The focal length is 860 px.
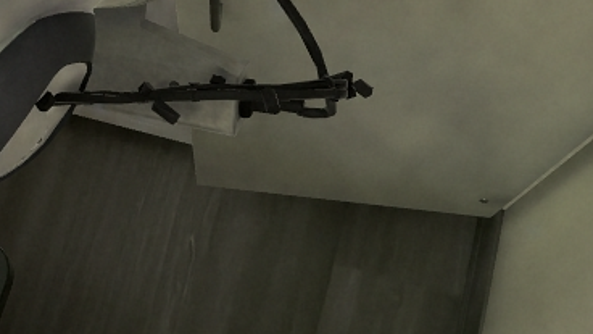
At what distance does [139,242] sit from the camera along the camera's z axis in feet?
4.400

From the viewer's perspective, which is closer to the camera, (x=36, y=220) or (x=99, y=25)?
(x=99, y=25)

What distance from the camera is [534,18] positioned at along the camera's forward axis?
0.700m

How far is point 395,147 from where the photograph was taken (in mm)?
1028

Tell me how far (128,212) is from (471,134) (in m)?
0.615

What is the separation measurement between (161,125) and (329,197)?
26.6cm

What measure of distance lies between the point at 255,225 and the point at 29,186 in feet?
1.187

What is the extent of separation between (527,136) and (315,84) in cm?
60.7

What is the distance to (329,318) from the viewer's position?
132.8 centimetres

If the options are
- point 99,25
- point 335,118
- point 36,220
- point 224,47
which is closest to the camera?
point 99,25

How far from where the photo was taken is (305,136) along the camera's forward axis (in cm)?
102.0

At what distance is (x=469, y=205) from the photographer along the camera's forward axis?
1.234 meters

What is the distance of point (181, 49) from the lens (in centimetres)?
44.5

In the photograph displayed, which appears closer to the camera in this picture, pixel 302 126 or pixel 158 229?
pixel 302 126

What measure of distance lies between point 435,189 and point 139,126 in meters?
0.443

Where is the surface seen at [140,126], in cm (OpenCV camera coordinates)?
(-23.0, -5.9, 126.7)

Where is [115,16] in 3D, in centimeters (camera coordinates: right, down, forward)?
(-9.5, -7.9, 45.1)

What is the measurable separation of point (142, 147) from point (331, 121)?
0.511 metres

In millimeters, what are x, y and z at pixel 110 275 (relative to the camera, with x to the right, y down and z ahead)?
(-288, 167, 1323)

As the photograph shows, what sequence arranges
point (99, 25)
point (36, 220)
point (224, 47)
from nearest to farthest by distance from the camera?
1. point (99, 25)
2. point (224, 47)
3. point (36, 220)

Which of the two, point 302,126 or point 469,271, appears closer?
point 302,126

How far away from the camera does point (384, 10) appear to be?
711 millimetres

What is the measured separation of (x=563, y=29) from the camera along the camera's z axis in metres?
0.713
